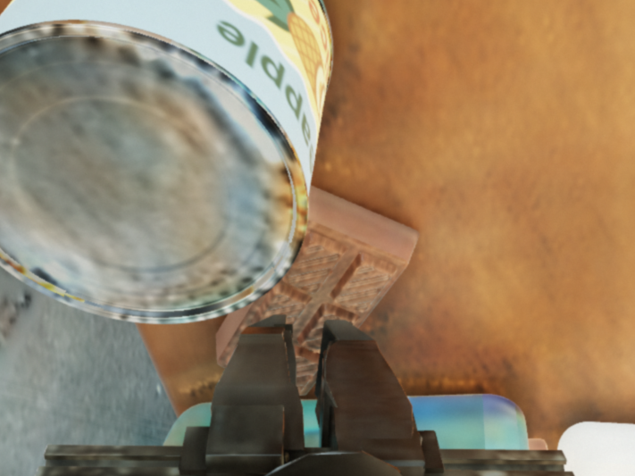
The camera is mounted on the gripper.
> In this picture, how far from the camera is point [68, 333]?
In camera coordinates, point [68, 333] has a depth of 21.1 cm.
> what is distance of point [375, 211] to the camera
Looking through the camera, point [375, 211] is about 20.4 cm away.
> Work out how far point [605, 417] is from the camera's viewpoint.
Measured from the camera, point [605, 417] is 24.9 cm away.
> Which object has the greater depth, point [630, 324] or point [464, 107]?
Ranking point [630, 324] and point [464, 107] by depth, the farther comes out as point [630, 324].
